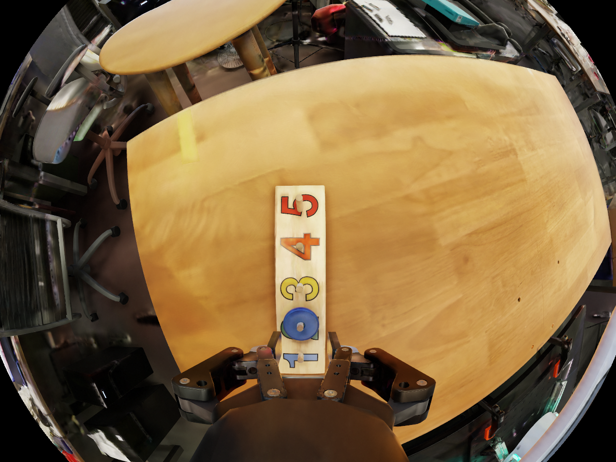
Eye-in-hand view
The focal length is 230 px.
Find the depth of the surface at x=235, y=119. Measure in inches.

10.5 in

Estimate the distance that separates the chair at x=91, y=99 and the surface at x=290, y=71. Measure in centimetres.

92.7 cm

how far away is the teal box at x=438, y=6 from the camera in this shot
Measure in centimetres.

47.7 cm

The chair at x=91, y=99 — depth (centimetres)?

51.0 cm

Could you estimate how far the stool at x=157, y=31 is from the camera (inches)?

10.2 in

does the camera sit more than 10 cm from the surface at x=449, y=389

yes

